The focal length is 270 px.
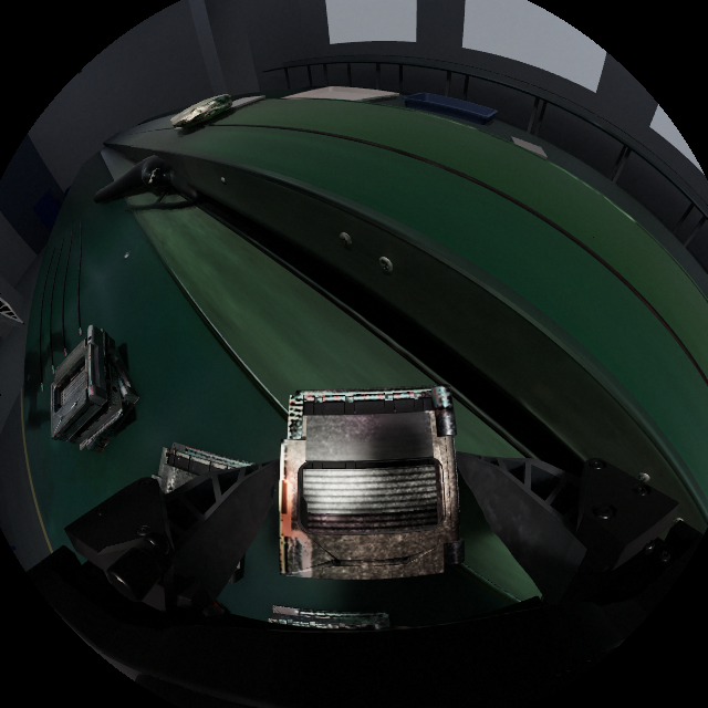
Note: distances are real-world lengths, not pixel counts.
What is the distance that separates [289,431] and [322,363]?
0.085 m

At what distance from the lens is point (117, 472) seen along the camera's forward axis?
0.157m

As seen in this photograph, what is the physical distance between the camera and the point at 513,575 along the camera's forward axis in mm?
117

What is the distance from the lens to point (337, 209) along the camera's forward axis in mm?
142

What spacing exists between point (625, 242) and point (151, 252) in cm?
52.6

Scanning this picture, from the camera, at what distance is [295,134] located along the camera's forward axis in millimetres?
215

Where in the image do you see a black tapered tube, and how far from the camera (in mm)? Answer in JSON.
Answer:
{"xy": [129, 181], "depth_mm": 358}

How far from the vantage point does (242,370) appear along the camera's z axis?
0.642 ft

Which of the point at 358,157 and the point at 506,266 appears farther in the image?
the point at 358,157

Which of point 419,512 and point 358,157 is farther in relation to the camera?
point 358,157

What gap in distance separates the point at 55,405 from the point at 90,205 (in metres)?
0.868

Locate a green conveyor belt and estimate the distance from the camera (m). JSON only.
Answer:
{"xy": [540, 257], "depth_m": 0.119}

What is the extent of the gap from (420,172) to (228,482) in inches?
8.37

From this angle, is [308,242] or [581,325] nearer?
[581,325]

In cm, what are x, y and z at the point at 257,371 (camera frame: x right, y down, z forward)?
(-7.3, 1.3, 19.5)

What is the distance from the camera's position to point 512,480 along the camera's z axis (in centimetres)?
6.4

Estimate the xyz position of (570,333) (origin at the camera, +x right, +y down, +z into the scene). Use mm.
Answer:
(100, -9, 98)

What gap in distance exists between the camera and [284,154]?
188mm

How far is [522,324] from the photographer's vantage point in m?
0.105
